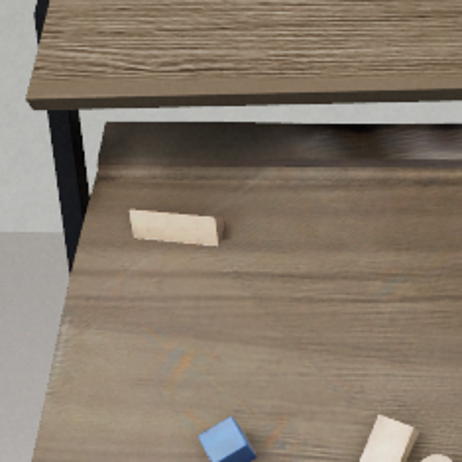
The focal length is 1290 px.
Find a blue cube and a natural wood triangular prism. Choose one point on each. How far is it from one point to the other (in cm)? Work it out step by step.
Blue cube: at (229, 443), depth ≈ 95.6 cm
Natural wood triangular prism: at (168, 225), depth ≈ 105.4 cm
Gap across the image ≈ 18.6 cm
Depth gap = 105.4 − 95.6 = 9.8 cm
Total distance = √(gap across the image² + depth gap²) = √(18.6² + 9.8²) = 21.0 cm
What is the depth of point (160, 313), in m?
1.041
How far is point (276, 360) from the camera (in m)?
1.007
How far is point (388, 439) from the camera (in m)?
0.948
